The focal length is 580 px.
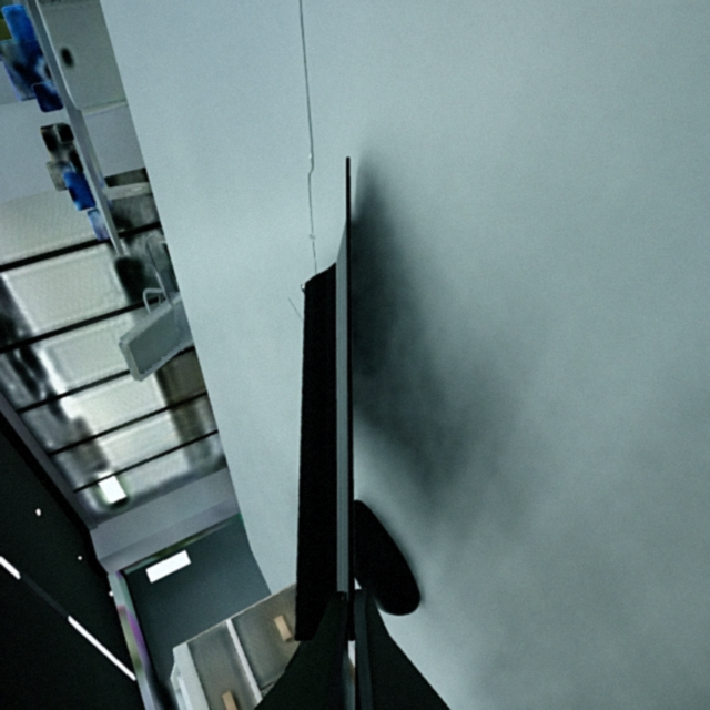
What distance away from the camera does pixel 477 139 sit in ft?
0.651

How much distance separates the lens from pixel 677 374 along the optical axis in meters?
0.161

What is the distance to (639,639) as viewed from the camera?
0.221 meters

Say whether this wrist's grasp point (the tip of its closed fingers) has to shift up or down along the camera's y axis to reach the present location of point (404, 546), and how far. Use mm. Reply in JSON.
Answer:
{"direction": "down", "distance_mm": 57}

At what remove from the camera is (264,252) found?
1.595 feet

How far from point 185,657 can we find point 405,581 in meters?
0.538

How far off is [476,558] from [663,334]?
20.9 cm

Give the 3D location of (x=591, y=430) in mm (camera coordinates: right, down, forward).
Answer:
(83, 27, 201)

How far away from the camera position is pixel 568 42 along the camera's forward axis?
153 mm

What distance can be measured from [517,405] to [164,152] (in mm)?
638

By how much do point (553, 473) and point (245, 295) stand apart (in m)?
0.442

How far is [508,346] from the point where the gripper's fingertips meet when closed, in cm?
11.7

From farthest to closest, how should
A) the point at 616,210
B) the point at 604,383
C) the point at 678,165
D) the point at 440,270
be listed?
the point at 440,270, the point at 604,383, the point at 616,210, the point at 678,165

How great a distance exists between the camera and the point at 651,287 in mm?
158

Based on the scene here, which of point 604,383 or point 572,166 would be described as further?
point 604,383

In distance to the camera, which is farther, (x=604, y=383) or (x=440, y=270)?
(x=440, y=270)

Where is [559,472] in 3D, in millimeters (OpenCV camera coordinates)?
(81, 46, 227)

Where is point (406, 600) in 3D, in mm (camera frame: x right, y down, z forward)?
(39, 187, 438)

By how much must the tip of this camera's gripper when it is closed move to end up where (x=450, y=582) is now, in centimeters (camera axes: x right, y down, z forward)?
(6.4, 6.1, 19.2)

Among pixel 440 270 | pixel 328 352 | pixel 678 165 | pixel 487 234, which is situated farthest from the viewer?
pixel 328 352

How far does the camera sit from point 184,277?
983 mm

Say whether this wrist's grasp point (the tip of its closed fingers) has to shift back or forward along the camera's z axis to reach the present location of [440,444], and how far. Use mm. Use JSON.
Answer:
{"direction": "forward", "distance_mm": 127}

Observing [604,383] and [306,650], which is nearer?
[306,650]

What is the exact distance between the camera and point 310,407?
30.9 cm

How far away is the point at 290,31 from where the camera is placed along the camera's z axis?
29.4 cm

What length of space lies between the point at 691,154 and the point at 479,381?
136 millimetres

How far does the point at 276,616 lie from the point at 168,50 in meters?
0.748
